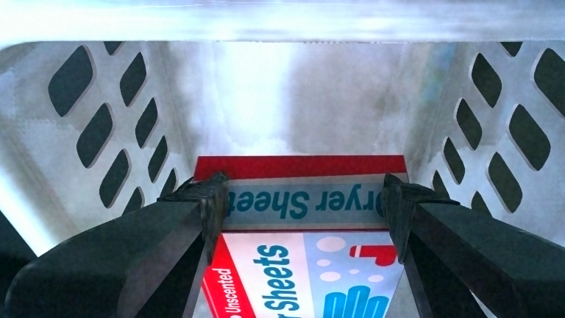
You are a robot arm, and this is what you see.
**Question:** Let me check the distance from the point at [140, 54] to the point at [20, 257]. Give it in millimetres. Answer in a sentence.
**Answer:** In the real scene, the point at [140, 54] and the point at [20, 257] are separated by 253 mm, point to point.

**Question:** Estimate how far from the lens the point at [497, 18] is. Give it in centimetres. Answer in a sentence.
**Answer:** From the viewpoint of this photo, the point at [497, 18] is 8.3 cm away.

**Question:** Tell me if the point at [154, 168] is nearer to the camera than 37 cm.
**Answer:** yes

